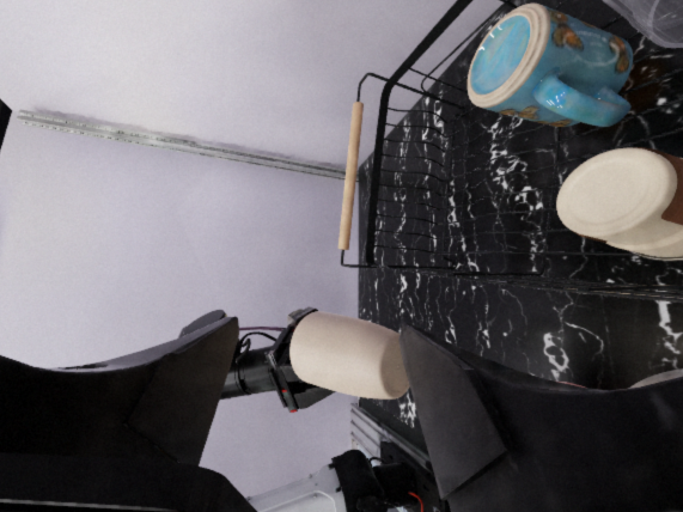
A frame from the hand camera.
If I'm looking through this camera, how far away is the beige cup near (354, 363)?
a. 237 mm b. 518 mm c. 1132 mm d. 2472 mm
a
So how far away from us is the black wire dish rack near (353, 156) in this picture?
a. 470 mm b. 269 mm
a
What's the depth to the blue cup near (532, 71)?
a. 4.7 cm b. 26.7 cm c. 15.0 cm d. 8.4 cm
b
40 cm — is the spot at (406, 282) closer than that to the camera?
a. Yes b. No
b
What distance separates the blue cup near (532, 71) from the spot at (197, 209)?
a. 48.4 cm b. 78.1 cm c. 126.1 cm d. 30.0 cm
b
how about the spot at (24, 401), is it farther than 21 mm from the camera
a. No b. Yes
b
